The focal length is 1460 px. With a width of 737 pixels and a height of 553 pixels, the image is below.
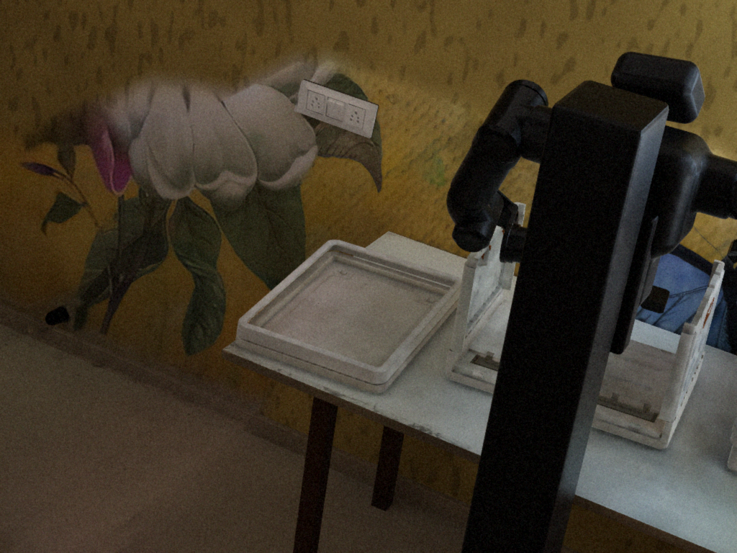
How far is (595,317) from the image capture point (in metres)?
2.35

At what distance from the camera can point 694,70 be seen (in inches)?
97.25

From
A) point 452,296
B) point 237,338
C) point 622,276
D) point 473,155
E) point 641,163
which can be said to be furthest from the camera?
point 452,296

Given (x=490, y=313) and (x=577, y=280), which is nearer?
(x=577, y=280)

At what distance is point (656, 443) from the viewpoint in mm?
2940

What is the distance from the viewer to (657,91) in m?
2.48

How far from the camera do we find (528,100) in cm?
259.0

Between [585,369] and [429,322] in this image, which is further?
[429,322]

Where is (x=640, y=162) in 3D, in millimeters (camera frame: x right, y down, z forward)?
(420, -176, 2249)

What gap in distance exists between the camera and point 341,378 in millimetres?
3009

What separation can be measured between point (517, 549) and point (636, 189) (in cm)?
70.9

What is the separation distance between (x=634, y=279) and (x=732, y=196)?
0.21 m

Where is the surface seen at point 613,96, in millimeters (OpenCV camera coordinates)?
(388, -284, 2306)

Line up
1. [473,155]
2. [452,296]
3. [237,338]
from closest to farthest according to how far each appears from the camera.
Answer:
[473,155]
[237,338]
[452,296]

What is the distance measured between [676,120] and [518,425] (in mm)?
596

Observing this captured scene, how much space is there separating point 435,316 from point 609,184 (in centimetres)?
101.7

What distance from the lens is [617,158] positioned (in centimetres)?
222.4

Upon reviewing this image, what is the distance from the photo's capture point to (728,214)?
2.45 meters

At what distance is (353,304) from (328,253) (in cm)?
21.6

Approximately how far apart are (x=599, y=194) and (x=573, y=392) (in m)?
0.36

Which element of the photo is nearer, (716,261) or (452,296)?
(716,261)

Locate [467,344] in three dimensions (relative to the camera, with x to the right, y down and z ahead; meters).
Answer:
(0.213, 0.146, 3.128)

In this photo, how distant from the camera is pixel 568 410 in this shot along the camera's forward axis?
7.988 feet
